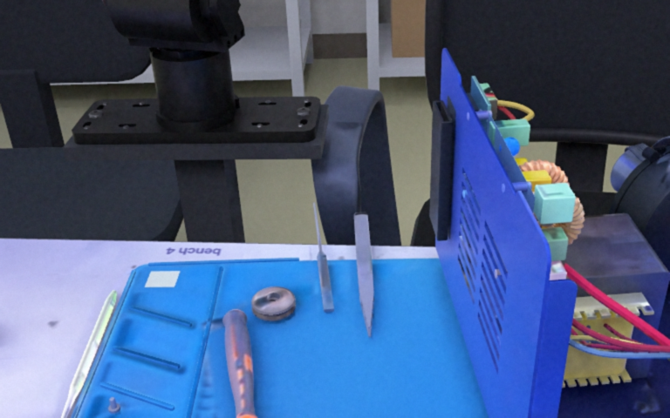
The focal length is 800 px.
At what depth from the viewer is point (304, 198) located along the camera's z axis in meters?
2.030

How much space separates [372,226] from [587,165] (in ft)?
1.234

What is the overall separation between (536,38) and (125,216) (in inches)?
23.55

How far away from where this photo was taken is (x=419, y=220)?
106.1cm

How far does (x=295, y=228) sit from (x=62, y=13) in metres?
0.853

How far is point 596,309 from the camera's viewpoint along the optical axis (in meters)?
0.337

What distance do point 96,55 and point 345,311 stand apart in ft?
2.983

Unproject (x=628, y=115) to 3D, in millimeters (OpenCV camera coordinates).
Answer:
(394, -126, 1072)

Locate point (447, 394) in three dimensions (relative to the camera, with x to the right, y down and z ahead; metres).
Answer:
(0.054, 0.090, 0.386)

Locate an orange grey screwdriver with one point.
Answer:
(240,385)

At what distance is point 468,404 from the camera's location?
380 mm

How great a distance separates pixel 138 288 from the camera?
1.545 ft

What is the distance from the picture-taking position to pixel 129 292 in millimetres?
468

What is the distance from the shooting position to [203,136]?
0.638 metres

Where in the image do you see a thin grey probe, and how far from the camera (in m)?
[323, 266], 0.477 m

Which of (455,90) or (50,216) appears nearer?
(455,90)

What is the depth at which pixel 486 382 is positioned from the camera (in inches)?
14.22

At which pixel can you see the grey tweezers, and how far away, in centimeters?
(363, 254), 48.2 centimeters

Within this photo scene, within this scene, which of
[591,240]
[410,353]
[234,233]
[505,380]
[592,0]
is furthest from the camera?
[592,0]

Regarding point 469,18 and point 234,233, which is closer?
point 234,233
